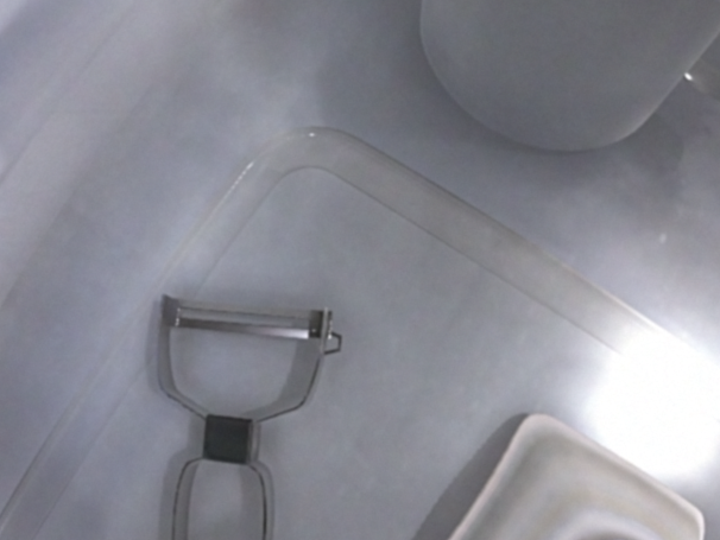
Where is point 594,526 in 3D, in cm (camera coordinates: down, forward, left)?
(6.7, 13.1, -6.2)

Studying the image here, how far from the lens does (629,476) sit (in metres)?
0.150

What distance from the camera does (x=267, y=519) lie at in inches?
6.12

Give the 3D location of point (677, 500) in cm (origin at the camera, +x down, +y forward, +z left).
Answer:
(7.5, 15.4, -10.3)

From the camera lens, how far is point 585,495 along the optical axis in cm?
13.8

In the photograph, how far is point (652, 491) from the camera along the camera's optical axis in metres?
0.148

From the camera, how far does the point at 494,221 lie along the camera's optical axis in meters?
0.192

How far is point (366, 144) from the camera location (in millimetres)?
200

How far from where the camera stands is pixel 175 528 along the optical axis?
15.4 centimetres

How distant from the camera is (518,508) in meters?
0.145
